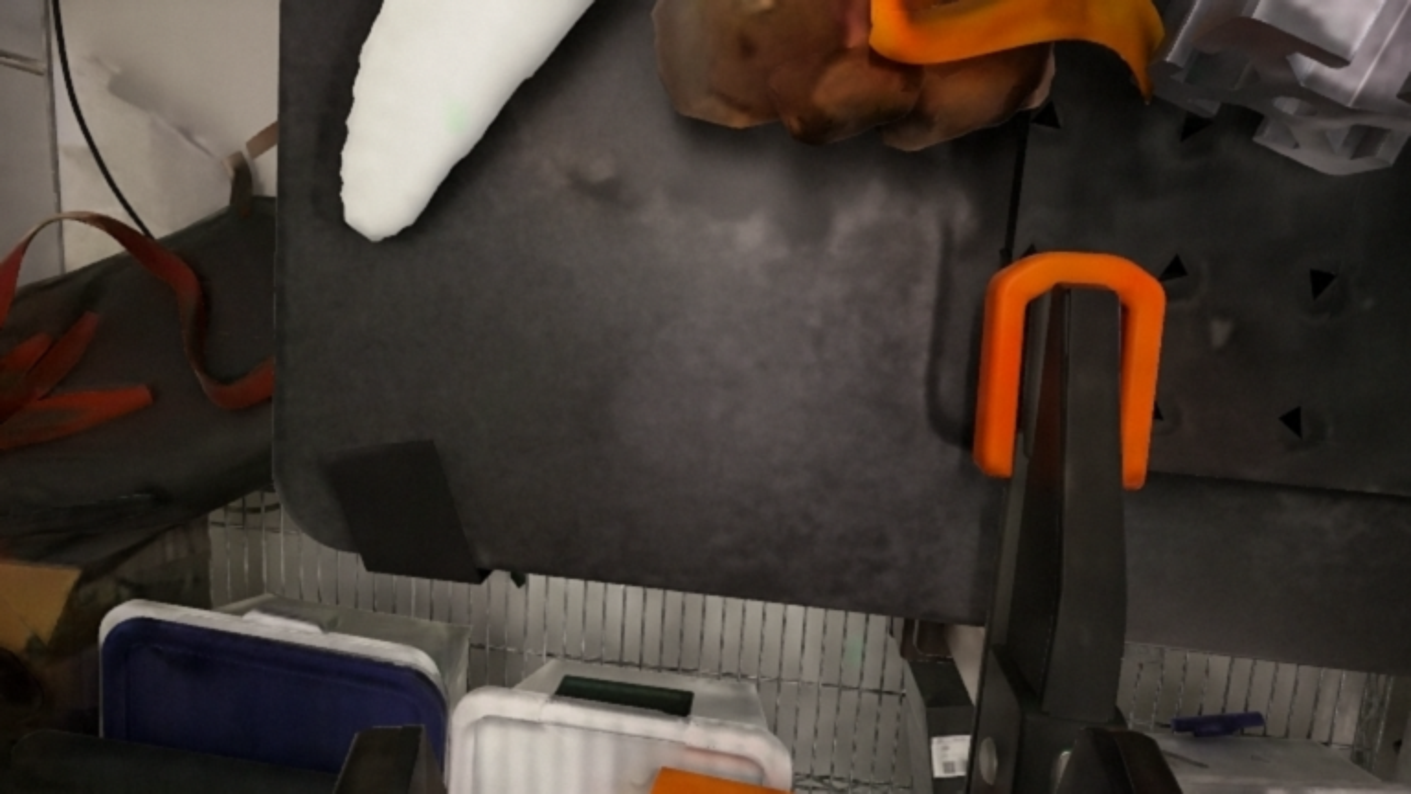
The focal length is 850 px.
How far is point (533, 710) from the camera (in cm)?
68.0
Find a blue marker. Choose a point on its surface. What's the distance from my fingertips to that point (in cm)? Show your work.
Where the fingertips would meet: pixel (749, 716), depth ≈ 10.3 cm
Blue marker: pixel (1226, 726), depth ≈ 79.1 cm
Forward = object depth - fingertip depth = 79.1 - 10.3 = 68.8 cm
Right of the fingertips ≈ 47.8 cm
Down from the fingertips ≈ 26.8 cm
Total distance = √(forward² + right² + down²) = √(68.8² + 47.8² + 26.8²) = 88.0 cm
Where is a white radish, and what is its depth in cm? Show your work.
Position in the image: (408, 83)
Edges: (371, 30), (488, 126)
Size in the image = √((488 - 371)² + (126 - 30)²) = 151 px
Actual size ≈ 2.8 cm
Depth = focal length × actual size / size in the image = 850 × 2.8 / 151 = 15.8 cm
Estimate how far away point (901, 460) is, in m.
0.176
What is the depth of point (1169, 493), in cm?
17.2
